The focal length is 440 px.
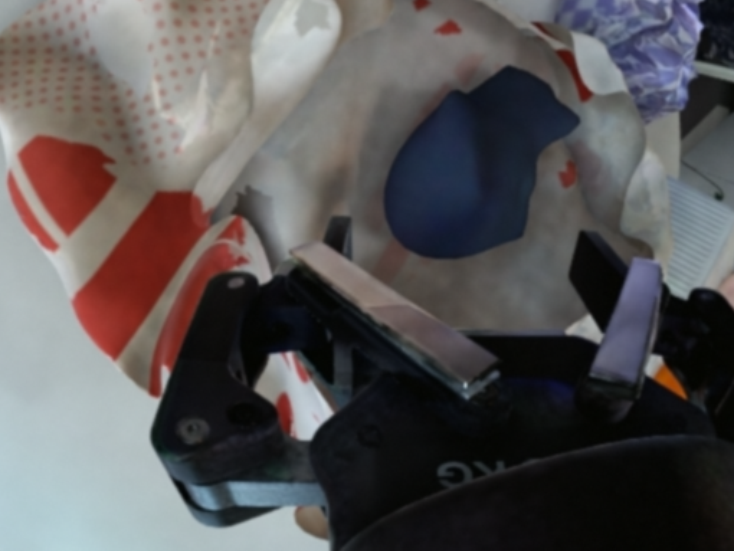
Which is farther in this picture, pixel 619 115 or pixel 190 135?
pixel 619 115

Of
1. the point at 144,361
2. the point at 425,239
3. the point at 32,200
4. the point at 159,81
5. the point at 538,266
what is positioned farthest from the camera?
the point at 538,266

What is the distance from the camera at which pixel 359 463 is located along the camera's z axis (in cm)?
6.8

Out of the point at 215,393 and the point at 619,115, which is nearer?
the point at 215,393

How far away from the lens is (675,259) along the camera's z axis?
0.998 ft

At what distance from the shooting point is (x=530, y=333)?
0.329ft

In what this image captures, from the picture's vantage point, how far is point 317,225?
0.754ft

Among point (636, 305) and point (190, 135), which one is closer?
point (636, 305)

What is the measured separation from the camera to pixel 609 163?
29.9cm

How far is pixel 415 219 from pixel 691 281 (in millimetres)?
245

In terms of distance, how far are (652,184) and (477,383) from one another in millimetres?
265

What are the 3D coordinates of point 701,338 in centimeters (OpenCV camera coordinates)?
(10.2, 2.2, 10.7)

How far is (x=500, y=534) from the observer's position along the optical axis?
37 mm

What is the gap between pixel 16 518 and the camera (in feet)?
0.781

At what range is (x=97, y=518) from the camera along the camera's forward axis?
280 millimetres

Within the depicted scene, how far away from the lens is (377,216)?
0.286 metres

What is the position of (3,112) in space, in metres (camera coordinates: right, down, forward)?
(-0.133, -0.055, 0.113)

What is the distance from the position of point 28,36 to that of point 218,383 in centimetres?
16.7

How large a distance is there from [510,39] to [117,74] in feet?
0.846

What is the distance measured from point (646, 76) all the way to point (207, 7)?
31.6cm

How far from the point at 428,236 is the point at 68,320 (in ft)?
0.694

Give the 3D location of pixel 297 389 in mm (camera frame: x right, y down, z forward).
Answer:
(-39, 63, 238)

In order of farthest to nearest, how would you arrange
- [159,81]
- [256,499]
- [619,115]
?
[619,115], [159,81], [256,499]
